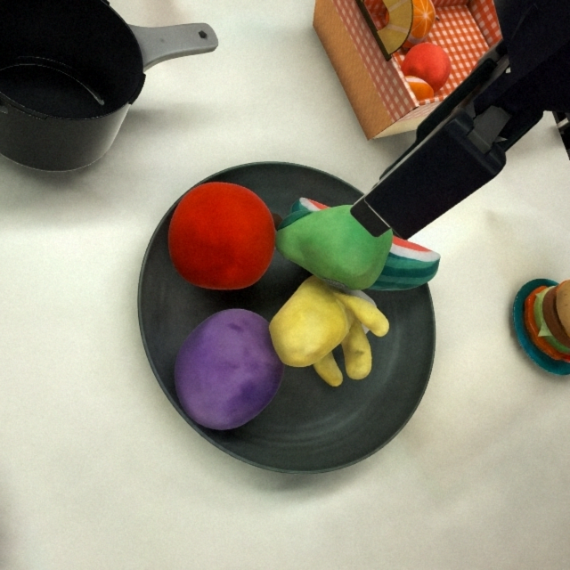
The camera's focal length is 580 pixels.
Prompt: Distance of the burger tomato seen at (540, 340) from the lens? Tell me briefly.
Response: The burger tomato seen at (540, 340) appears at a camera distance of 55.4 cm.

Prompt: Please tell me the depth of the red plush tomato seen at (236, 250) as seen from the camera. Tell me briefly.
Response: Looking through the camera, the red plush tomato seen at (236, 250) is about 39.9 cm away.

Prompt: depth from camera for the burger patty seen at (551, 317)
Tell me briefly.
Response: The range from the camera to the burger patty seen at (551, 317) is 54.3 cm.

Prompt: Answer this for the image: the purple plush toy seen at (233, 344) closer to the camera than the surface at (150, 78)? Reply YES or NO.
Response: YES

